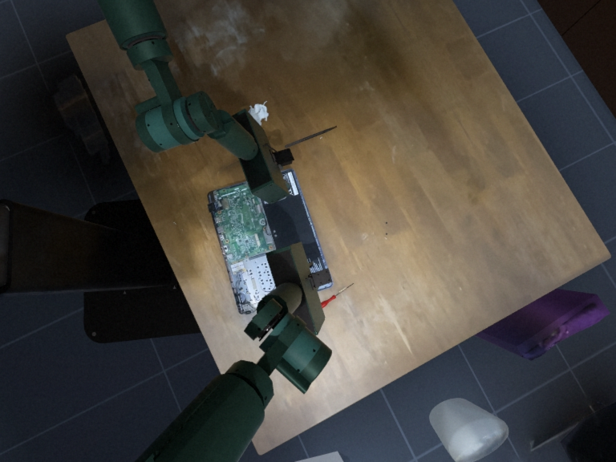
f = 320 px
### Ranking point (26, 222) and point (119, 331) by distance from the camera, which comes out farther?
My answer is point (119, 331).

### How far is point (578, 2) from where the picture was taken?
I'd estimate 1479 millimeters.

### What's the distance to point (559, 21) from the camera position?
1586 millimeters, roughly.

